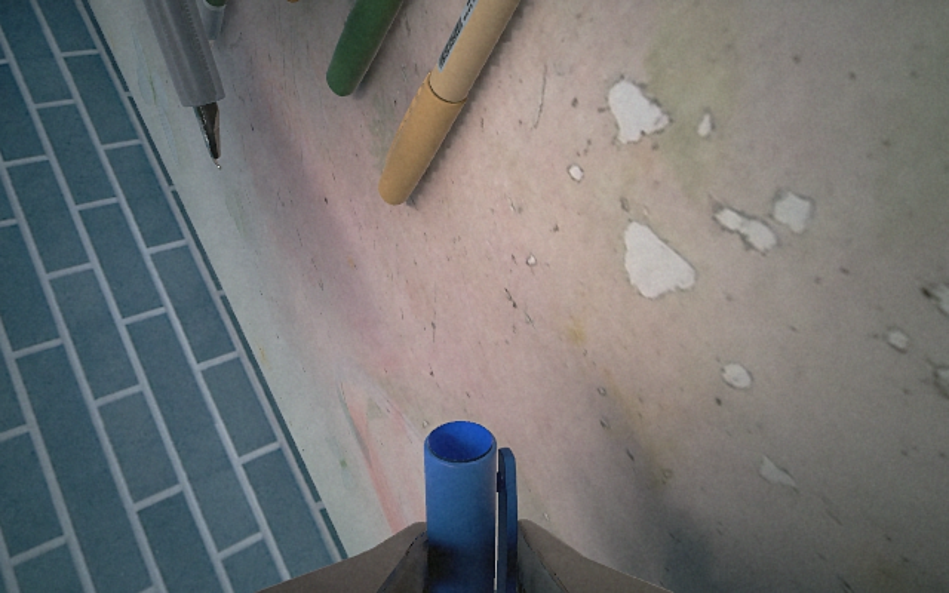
tool-frame planar end effector move to the tan pen cap near (423,113): left: 15 mm / up: 97 mm
planar end effector move to the tan pen near (447,74): left: 7 mm / up: 106 mm
the green pen cap near (356,57) sideways distance from gripper: left: 40 mm
the tan pen near (447,74) forward distance from tips along the gripper's axis: 65 mm
